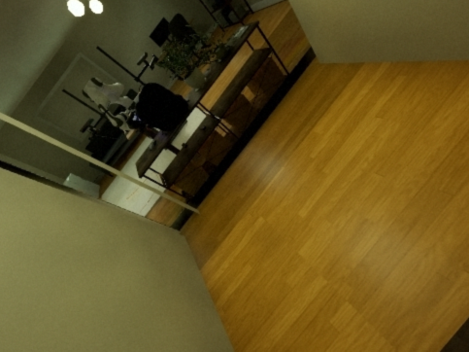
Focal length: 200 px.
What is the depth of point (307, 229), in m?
1.392
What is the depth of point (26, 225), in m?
1.097
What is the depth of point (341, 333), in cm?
103.1
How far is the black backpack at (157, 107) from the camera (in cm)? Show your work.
Physical size ≈ 34.6 cm
Opposite edges: (147, 124), (169, 90)
Size in pixels = √((169 − 147)² + (124 − 90)²) = 40 px
Distance = focal length × physical size ÷ size in pixels = 200 × 34.6 ÷ 40 = 173.0 cm
